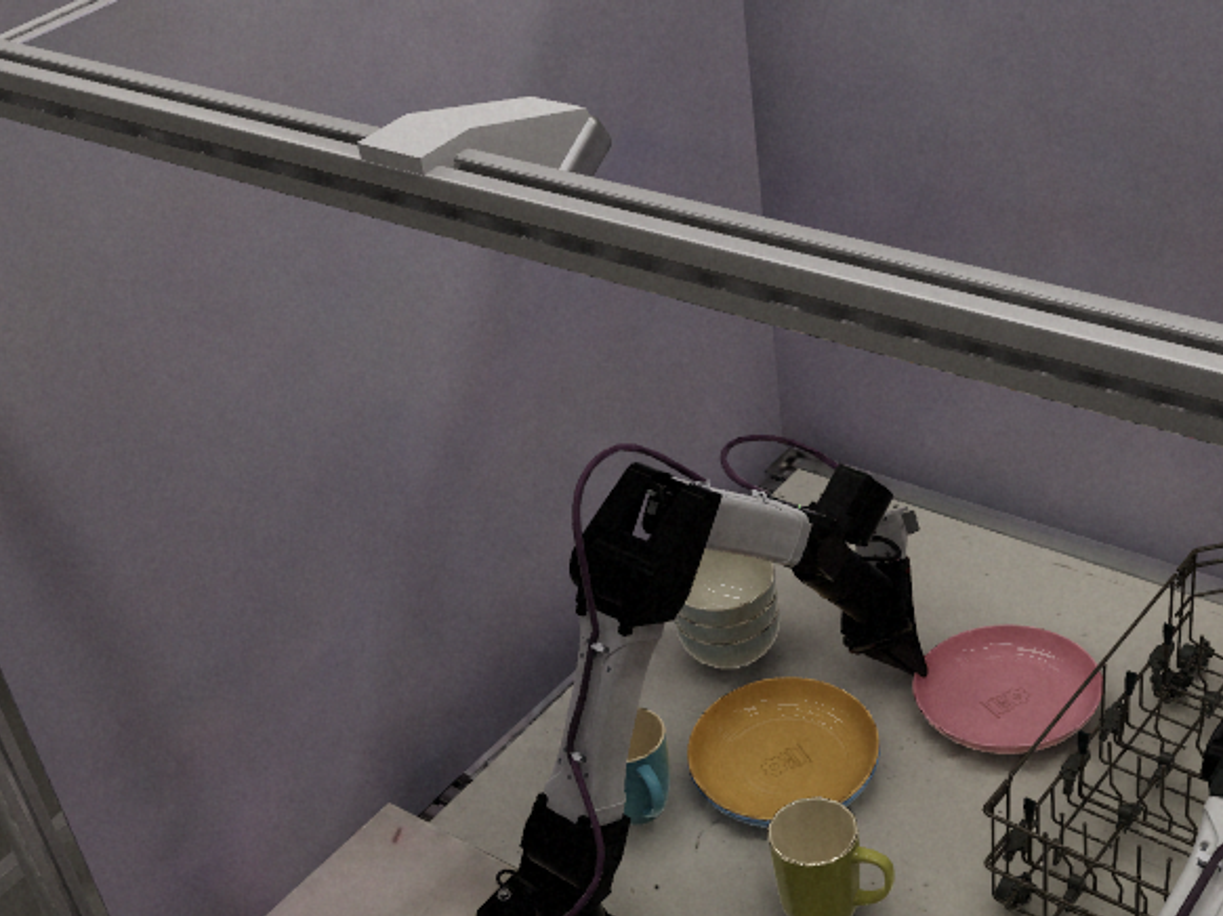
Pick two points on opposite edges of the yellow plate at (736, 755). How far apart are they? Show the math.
True size: about 19.8 cm
Opposite edges: (689, 770), (874, 722)
Size in pixels = sqrt((874 - 689)^2 + (770 - 722)^2) = 191 px
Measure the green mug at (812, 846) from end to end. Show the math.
True size: about 11.6 cm
Opposite edges: (787, 804), (853, 911)
Size in pixels = sqrt((853 - 787)^2 + (911 - 804)^2) = 126 px
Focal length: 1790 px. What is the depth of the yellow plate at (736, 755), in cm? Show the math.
Distance = focal length * true size / size in pixels = 1790 * 19.8 / 191 = 185.6 cm
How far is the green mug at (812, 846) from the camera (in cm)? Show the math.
Distance = focal length * true size / size in pixels = 1790 * 11.6 / 126 = 164.8 cm
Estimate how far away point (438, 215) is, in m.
0.780
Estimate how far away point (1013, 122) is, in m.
1.869
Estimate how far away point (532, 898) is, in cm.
165.0
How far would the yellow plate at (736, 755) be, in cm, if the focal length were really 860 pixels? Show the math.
Distance = focal length * true size / size in pixels = 860 * 19.8 / 191 = 89.2 cm
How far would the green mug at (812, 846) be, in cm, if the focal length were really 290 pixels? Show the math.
Distance = focal length * true size / size in pixels = 290 * 11.6 / 126 = 26.7 cm
